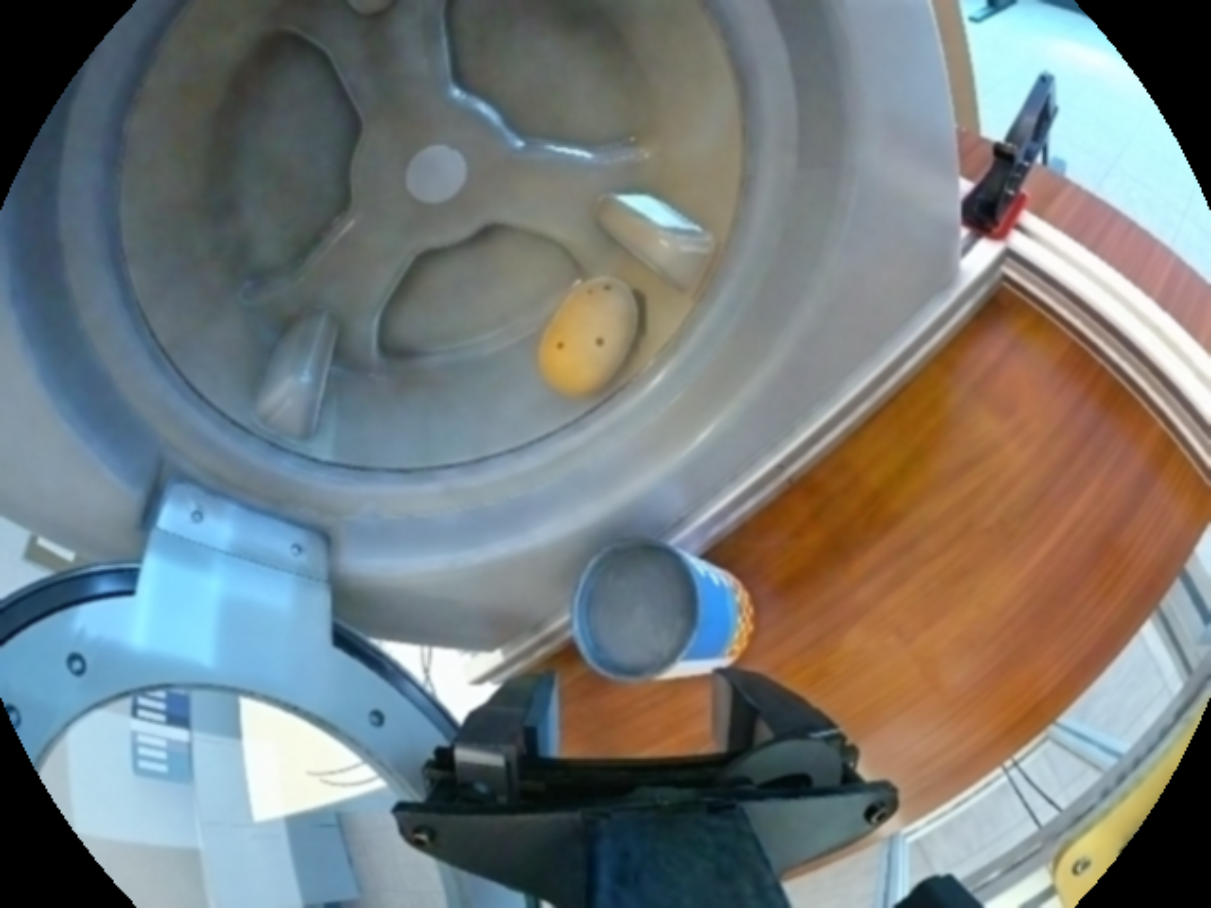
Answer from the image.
Is the potato @ (604, 339) more than 50 millimetres wide, edge to edge?
[A] Yes
[B] No
Answer:
[B]
Longest visible extent of the potato @ (604, 339)?
[A] 108 millimetres
[B] 204 millimetres
[C] 57 millimetres
Answer:
[C]
